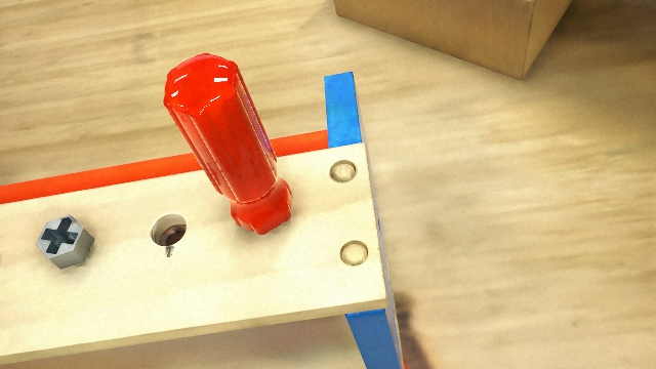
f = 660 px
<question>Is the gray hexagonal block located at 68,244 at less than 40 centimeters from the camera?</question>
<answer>Yes</answer>
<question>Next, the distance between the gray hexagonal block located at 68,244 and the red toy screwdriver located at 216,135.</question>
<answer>9.5 centimeters</answer>
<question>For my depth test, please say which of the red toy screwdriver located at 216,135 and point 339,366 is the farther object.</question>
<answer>Point 339,366</answer>
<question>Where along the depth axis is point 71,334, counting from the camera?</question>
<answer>25.0 centimeters</answer>
